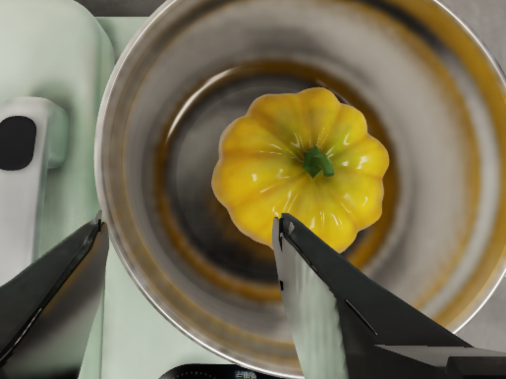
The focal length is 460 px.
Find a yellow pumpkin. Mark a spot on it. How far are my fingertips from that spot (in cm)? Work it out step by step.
Where the fingertips would meet: pixel (191, 238), depth ≈ 12.7 cm
Yellow pumpkin: pixel (314, 176), depth ≈ 19.7 cm
Forward = object depth − fingertip depth = 19.7 − 12.7 = 7.0 cm
Right of the fingertips ≈ 5.3 cm
Down from the fingertips ≈ -1.3 cm
Straight-line distance = √(forward² + right² + down²) = √(7.0² + 5.3² + (-1.3)²) = 8.9 cm
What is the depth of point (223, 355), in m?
0.153
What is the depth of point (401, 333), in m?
0.075
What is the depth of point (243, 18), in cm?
21.4
